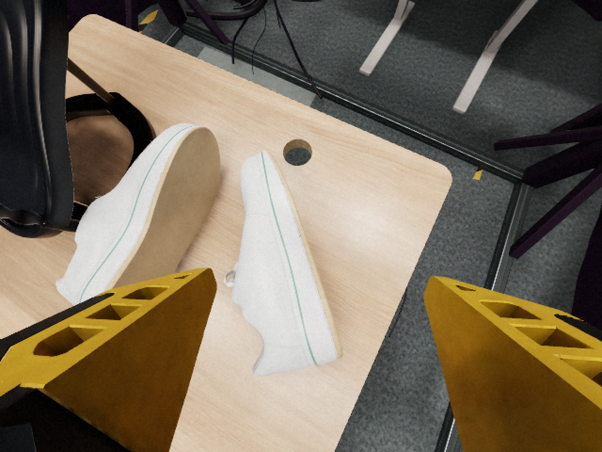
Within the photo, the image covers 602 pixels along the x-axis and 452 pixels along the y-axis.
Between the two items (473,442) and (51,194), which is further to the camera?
(51,194)

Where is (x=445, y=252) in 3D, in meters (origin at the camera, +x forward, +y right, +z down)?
(0.887, 0.611, 0.113)

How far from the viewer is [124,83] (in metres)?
0.398

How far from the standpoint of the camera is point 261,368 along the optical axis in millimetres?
226

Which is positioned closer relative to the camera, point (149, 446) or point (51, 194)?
point (149, 446)

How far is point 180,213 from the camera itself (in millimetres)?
281

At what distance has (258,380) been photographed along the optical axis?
0.287 meters

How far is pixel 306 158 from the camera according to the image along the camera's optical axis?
39.48 inches

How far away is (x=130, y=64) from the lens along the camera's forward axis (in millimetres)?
407

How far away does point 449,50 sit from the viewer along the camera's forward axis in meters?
1.088

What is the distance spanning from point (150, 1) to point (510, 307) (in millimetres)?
2008

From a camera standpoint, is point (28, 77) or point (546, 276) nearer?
point (28, 77)

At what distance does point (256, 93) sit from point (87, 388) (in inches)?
17.11

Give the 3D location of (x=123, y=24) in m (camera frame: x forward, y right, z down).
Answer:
(1.185, -1.002, -1.141)

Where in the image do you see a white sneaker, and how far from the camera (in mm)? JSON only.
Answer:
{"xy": [293, 330], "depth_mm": 217}

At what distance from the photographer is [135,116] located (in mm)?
365

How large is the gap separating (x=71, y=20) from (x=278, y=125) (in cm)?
150.5

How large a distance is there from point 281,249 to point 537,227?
3.373 feet
